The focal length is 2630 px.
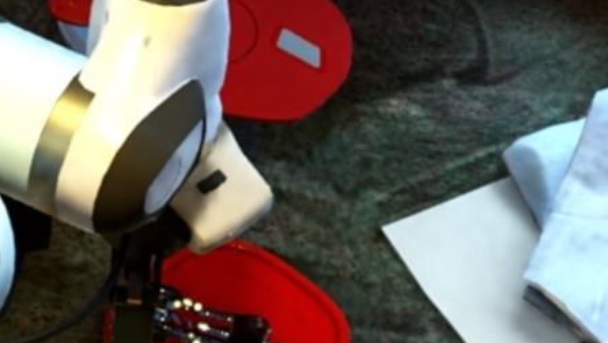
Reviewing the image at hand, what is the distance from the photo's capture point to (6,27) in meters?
1.586

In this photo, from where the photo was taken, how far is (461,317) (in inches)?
78.10

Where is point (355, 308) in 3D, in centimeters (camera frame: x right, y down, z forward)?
(3.9, 10.3, 198.1)

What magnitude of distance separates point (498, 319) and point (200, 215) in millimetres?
403

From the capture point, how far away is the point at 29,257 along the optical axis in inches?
77.88

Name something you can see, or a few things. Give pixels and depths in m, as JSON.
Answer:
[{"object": "white paper", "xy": [475, 266], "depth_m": 2.018}]

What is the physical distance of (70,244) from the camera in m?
1.991

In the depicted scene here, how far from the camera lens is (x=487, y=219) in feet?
6.727

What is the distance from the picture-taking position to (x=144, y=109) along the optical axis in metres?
1.549

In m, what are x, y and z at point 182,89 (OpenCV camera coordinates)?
(-0.073, -0.049, 1.574)

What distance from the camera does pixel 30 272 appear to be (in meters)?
1.969

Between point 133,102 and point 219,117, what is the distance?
0.452 feet

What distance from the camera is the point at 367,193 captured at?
2.057 metres
